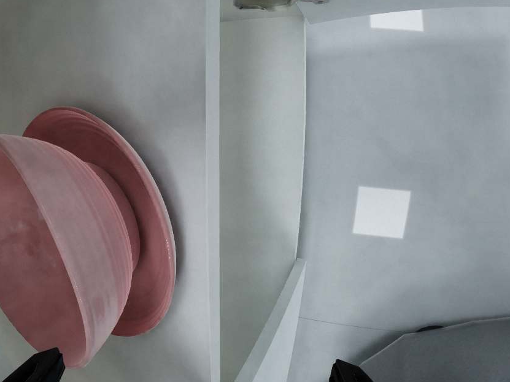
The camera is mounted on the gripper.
(1) Which way and how far, horizontally and vertically, to line the fingers up with pixel (x=96, y=279)? Report lengths in meters. Tell me briefly.
Solution: The move is 0.045 m left and 0.011 m up.
(2) How far off are the gripper fingertips from the pink bowl at (x=64, y=294)? Report lengths in meters. Tell me briefly.
Solution: 0.164 m, roughly.
(3) Pixel (x=39, y=214) — how much sideways and how much up or down to line up? Report lengths in meters. Tell me briefly.
Solution: Translate 0.135 m left and 0.004 m up.
(4) Sideways adjustment for pixel (x=43, y=281)? Report lengths in meters. Tell me briefly.
Solution: Probably 0.132 m left.
(5) how far ahead of the gripper tips is pixel (x=43, y=281) along its axis
Report lengths in meters. Tell me briefly.
Solution: 0.110 m forward.
(6) Approach-axis distance from fingertips to pixel (x=39, y=214), please. Report lengths in meters. Tell me briefly.
Solution: Approximately 0.129 m.
